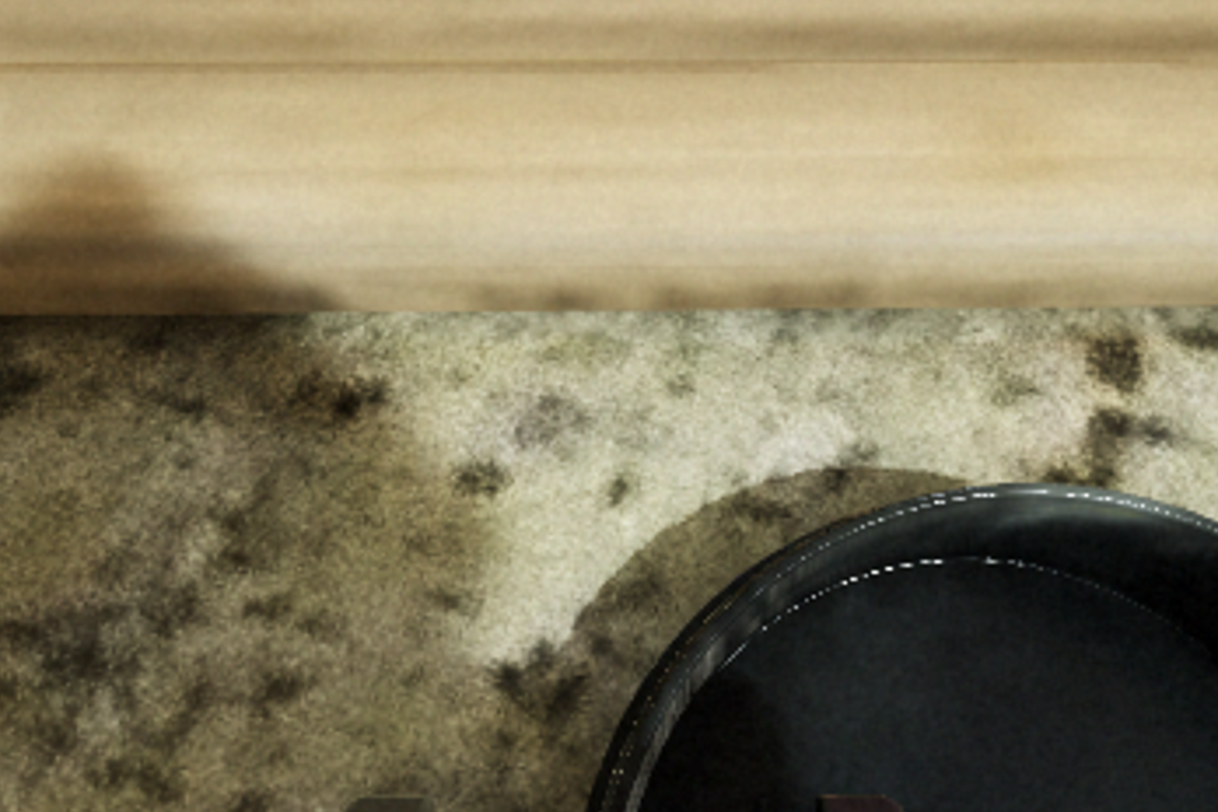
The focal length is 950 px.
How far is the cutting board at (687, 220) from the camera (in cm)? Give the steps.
Actual span ≈ 3.3 cm
Edge pixels: (687, 63), (688, 310)
Span in the image = √((688 - 687)² + (310 - 63)²) = 247 px
Distance from the camera = focal length × actual span / span in the image = 950 × 3.3 / 247 = 12.7 cm
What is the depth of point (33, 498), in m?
0.128
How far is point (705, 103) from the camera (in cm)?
12.7
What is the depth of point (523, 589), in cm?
12.4
